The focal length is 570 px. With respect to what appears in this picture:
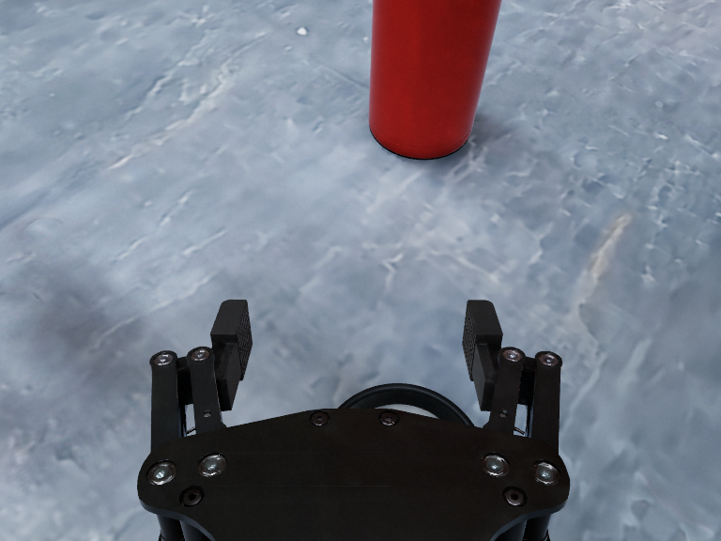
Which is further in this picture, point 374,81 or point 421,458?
point 374,81

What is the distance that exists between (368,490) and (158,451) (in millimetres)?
47

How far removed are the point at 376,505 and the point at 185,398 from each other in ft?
0.235

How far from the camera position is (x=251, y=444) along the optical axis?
0.409ft

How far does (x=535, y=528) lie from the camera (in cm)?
12.3

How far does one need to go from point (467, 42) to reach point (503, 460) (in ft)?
0.729

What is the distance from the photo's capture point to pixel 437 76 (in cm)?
29.3

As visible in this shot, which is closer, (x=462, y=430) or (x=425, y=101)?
(x=462, y=430)

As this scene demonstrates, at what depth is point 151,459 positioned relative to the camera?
0.398ft

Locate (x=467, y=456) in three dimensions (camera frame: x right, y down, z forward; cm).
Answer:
(2.3, 4.0, 12.2)

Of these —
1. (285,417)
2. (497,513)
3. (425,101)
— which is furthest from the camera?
(425,101)

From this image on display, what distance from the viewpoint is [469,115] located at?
1.080 ft

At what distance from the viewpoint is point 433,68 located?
11.38 inches

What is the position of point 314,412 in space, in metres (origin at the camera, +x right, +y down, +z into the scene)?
(-0.011, 0.034, 0.134)

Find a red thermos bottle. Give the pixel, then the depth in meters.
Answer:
[416, 97], 0.305 meters

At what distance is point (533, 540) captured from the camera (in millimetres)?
126

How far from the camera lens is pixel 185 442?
0.125 meters

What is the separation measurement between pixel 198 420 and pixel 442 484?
0.059 m
